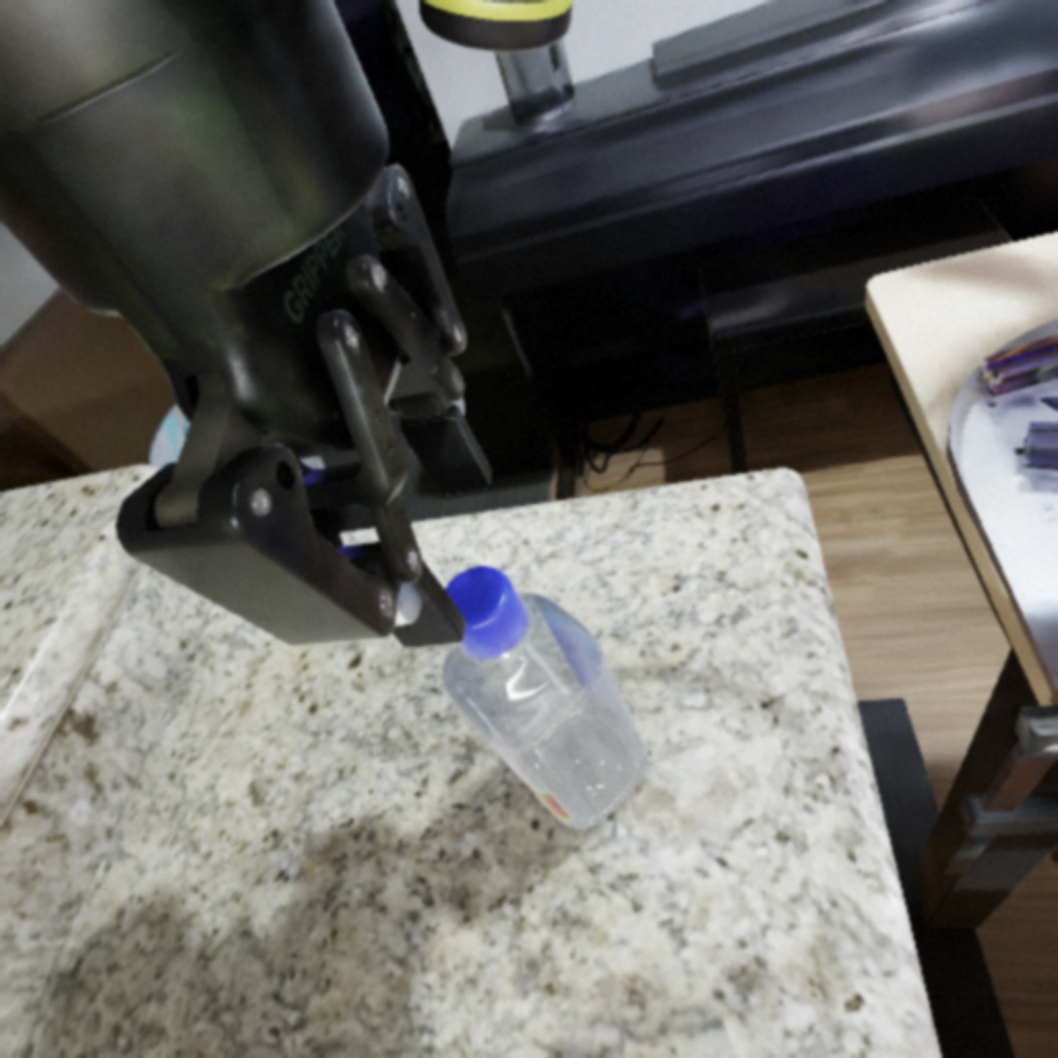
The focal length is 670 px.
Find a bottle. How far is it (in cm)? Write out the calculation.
Position in the image: (565, 740)
Edge pixels: (502, 757), (607, 662)
Apparent span = sqrt((607 - 502)^2 + (757 - 662)^2) = 142 px
Physical span: about 6.0 cm
Distance = focal length * physical span / apparent span = 670 * 6.0 / 142 = 28.3 cm
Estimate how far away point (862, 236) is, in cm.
132.1
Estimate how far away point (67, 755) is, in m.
0.43
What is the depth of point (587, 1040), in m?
0.30
